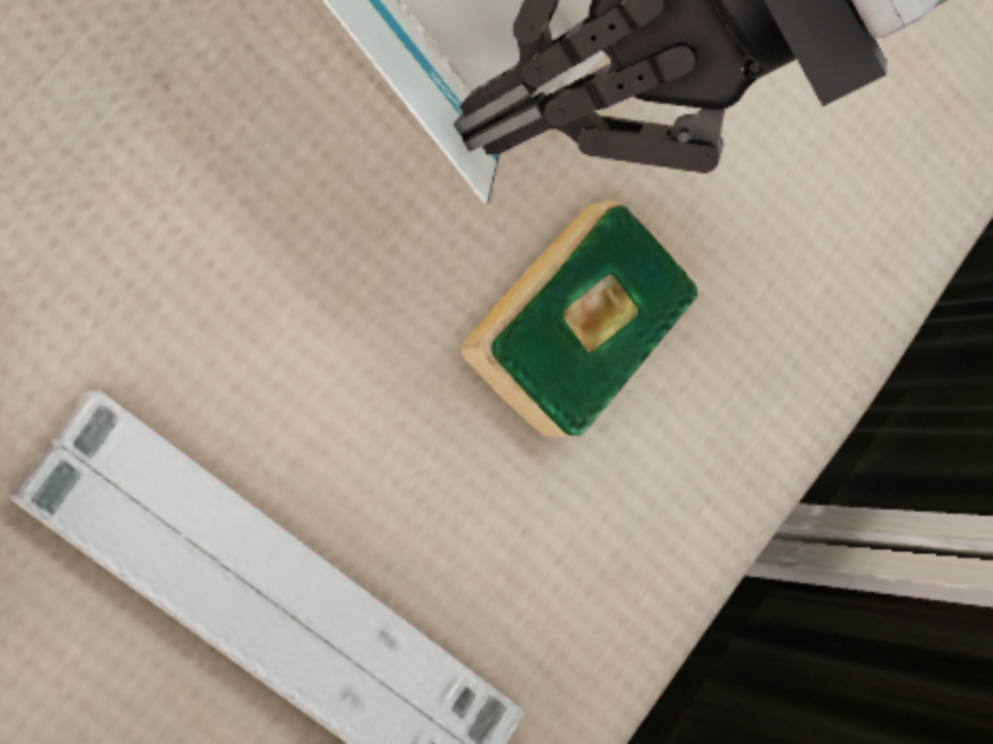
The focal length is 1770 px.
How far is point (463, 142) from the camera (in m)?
0.77
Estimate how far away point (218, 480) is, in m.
0.80
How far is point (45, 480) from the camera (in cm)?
76.7
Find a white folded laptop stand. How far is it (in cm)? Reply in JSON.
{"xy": [83, 491], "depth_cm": 77.4}
